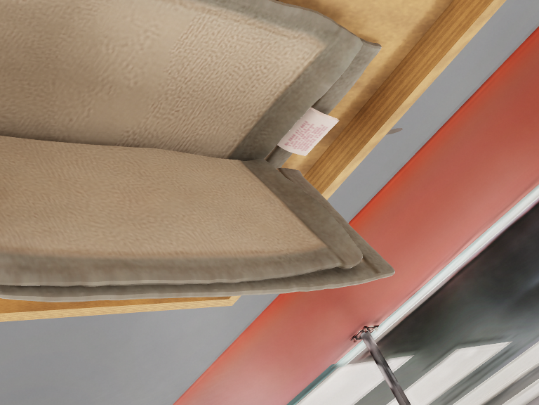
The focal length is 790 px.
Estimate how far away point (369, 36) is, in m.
0.370
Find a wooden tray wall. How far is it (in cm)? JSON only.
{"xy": [387, 100], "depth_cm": 40.2}
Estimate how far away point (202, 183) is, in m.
0.336
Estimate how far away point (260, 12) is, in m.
0.317
